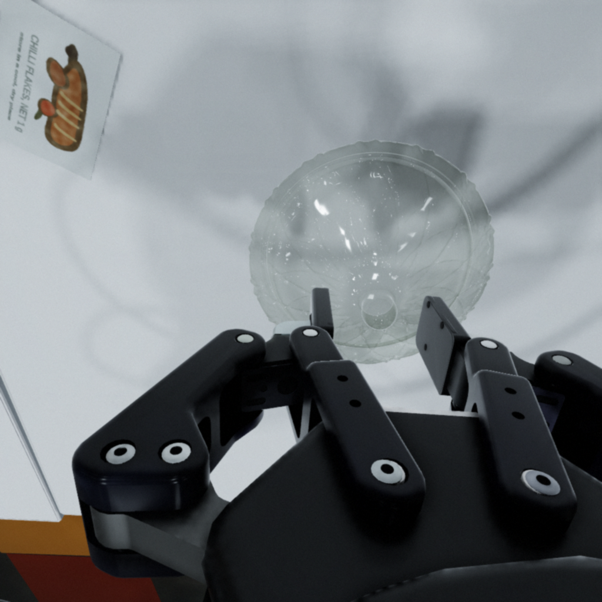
(1) What distance separates the spot at [566, 357] from the camera in centimeters?
Solution: 11.8
(2) Does the spot at [600, 4] sit beyond the 10 centimeters mark from the camera?
Solution: Yes
(3) How far back from the lens is the spot at [171, 444] in centimeters?
Solution: 7.9
(4) what depth is the spot at [482, 463] at
[centimeters]
Solution: 8.2
